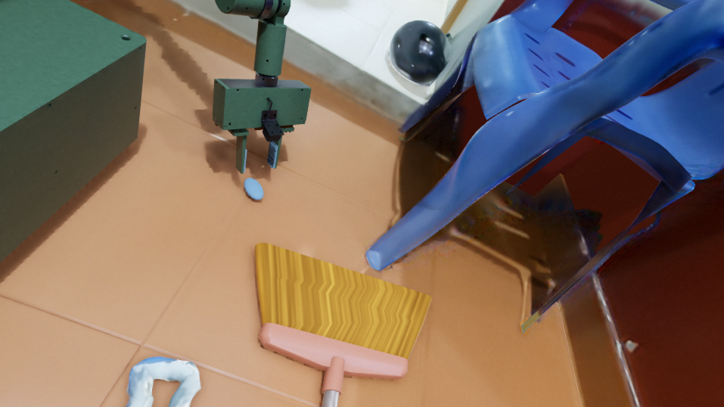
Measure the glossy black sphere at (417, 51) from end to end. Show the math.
True span ≈ 17.5 cm
Opposite edges: (405, 77), (432, 23)
Span in the image = √((432 - 405)² + (77 - 23)²) = 60 px
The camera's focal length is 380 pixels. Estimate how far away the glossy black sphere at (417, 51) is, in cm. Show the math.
Distance = focal length · true span / span in the image = 380 · 17.5 / 60 = 110.8 cm
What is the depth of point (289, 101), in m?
0.665
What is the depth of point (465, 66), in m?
0.903
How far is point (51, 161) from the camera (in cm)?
44.9
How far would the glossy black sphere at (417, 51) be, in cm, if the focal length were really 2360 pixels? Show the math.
Distance = focal length · true span / span in the image = 2360 · 17.5 / 60 = 688.3 cm
